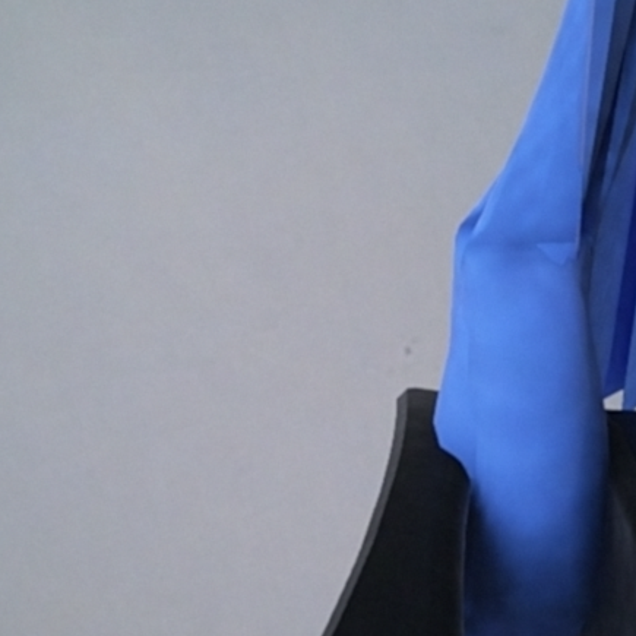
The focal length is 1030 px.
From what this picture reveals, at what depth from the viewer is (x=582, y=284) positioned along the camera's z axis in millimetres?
86

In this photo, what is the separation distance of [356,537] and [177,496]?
0.284 ft

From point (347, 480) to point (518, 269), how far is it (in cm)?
38.6

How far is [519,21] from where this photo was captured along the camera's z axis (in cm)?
52.5

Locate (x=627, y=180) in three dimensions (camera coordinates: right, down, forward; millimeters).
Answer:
(40, -18, 130)

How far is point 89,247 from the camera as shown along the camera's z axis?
0.422 metres

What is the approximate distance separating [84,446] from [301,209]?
0.141 meters

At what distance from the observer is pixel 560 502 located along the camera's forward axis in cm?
8.0

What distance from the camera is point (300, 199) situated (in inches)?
18.28

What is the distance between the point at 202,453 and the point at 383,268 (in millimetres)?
122

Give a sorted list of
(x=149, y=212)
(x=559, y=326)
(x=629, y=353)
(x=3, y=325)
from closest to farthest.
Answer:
(x=559, y=326), (x=629, y=353), (x=3, y=325), (x=149, y=212)

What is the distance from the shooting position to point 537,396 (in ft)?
0.264

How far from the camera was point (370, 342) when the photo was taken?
18.67 inches

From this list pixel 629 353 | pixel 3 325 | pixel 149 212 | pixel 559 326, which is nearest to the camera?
pixel 559 326

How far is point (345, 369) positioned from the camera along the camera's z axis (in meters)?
0.468

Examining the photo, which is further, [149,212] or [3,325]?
[149,212]

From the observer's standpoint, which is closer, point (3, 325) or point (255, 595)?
point (3, 325)

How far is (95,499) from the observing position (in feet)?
1.364

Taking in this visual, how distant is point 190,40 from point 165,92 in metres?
0.027

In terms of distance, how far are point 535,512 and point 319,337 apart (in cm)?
38.3

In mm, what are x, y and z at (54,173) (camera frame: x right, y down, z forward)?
(-105, -58, 419)

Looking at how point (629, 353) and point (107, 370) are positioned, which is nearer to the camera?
point (629, 353)

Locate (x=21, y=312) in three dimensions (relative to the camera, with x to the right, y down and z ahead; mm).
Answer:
(-116, -2, 409)
